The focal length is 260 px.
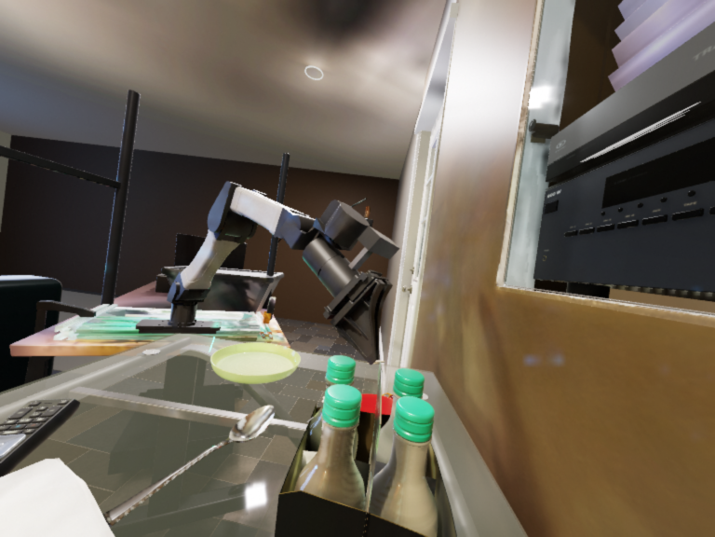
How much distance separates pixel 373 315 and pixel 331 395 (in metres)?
0.217

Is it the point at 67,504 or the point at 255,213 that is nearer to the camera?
the point at 67,504

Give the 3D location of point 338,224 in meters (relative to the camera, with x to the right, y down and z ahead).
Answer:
(-0.029, -0.067, 0.398)

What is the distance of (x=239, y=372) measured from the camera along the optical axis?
1.756ft

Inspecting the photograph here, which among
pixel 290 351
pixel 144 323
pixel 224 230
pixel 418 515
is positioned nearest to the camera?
pixel 418 515

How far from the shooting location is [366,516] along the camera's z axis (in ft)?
0.506

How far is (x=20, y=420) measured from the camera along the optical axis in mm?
296

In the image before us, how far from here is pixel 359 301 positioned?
385mm

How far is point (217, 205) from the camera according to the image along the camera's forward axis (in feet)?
1.934

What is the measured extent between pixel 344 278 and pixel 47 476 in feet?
1.146

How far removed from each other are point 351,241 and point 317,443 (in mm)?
270

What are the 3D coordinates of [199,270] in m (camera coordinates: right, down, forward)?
(-0.403, 0.006, 0.668)

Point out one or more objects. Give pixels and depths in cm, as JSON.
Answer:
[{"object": "green plate", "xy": [236, 361], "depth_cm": 58.6}, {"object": "bottle", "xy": [414, 422], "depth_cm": 16.4}, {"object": "silver spoon", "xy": [256, 427], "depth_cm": 37.3}, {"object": "black remote control", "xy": [26, 429], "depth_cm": 28.8}]

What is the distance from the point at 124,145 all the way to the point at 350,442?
4.026 feet

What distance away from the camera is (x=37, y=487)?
0.731 feet

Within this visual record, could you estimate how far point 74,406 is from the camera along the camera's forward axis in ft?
1.122

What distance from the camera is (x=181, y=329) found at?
725 millimetres

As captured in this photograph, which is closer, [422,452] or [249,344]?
[422,452]
